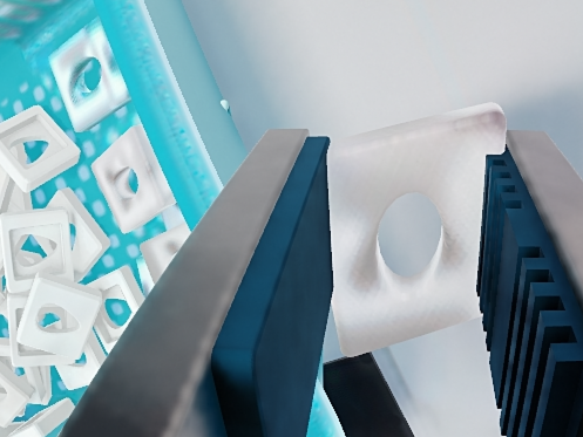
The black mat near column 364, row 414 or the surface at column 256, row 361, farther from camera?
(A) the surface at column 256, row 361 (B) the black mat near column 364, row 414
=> B
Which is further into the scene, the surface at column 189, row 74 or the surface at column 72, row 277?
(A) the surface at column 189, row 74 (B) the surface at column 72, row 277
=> B
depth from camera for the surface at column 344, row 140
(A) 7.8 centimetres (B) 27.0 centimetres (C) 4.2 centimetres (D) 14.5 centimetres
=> A
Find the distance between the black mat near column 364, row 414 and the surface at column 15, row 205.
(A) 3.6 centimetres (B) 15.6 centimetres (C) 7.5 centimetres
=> B
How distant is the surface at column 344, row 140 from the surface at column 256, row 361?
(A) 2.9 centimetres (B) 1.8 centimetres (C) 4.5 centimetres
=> C
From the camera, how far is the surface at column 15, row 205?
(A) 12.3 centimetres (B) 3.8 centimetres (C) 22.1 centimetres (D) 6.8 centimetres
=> C
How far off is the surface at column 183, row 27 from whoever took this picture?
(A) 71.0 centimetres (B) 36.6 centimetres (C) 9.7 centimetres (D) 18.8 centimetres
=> D
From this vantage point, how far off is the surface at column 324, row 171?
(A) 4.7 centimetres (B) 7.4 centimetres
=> B
